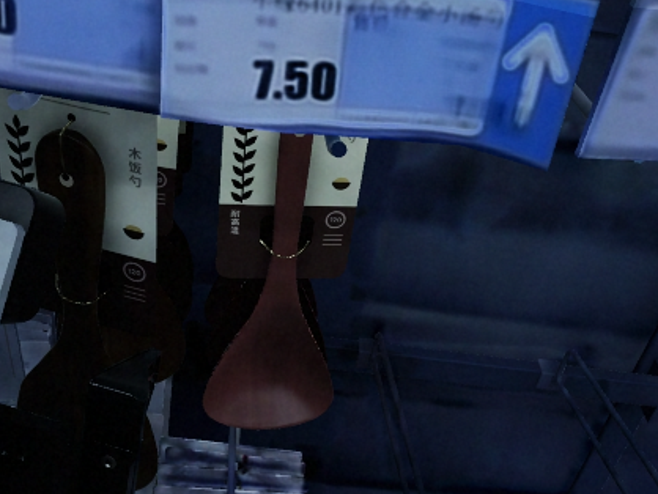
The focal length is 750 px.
Query: In three-dimensional space, how far apart are pixel (x=509, y=247) and pixel (x=93, y=493)? Roughly is fine.
Result: 19 inches
Query: What's the depth to the red ladle at (x=282, y=205)? Roughly is fine.
Result: 15 inches
Query: What's the z-distance of pixel (x=95, y=66) from the camera? Roughly is fine.
Result: 7 inches
